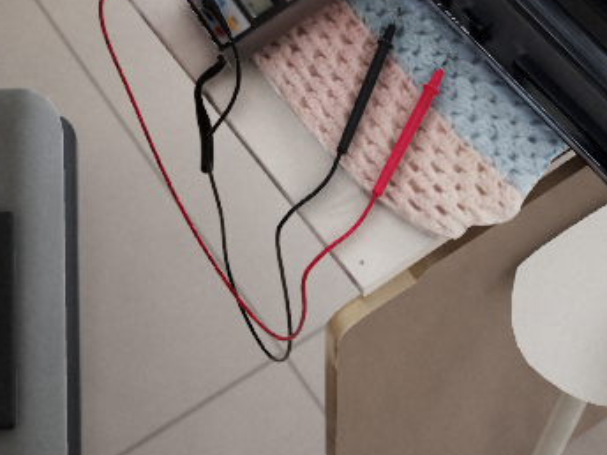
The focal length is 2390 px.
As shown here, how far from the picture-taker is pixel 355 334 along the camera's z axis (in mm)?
1549

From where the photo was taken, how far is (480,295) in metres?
1.652

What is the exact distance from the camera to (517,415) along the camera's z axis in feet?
6.617

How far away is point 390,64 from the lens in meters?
1.563

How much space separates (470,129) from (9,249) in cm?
67.3

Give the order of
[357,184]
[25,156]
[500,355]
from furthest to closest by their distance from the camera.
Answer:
[25,156] > [500,355] > [357,184]

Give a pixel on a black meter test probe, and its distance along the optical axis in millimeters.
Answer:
[378, 59], 1553 millimeters

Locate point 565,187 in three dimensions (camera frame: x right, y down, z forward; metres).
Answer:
(0.172, -0.026, 1.566)

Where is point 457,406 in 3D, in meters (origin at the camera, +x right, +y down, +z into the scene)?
(0.120, 0.139, 1.867)

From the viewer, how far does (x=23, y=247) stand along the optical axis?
83.17 inches

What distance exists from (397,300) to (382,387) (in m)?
0.159

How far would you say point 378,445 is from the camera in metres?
1.816

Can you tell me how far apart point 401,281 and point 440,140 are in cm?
9.4

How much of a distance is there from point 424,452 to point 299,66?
18.51 inches

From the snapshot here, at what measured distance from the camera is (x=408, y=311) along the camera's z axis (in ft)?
5.180

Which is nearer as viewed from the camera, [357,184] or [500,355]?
[357,184]

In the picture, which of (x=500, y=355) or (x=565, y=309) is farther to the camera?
(x=500, y=355)

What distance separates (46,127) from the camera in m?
2.169
